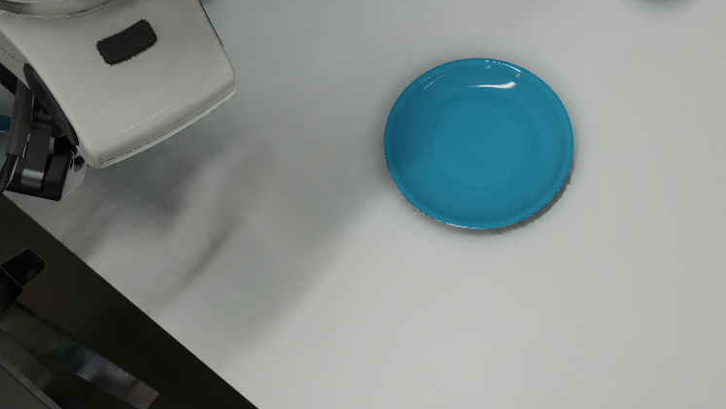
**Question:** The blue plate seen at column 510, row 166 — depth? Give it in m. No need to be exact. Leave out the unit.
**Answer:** 0.55

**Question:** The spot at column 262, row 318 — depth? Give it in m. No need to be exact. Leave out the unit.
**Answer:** 0.54

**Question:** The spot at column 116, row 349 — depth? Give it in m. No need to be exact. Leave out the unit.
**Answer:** 1.23

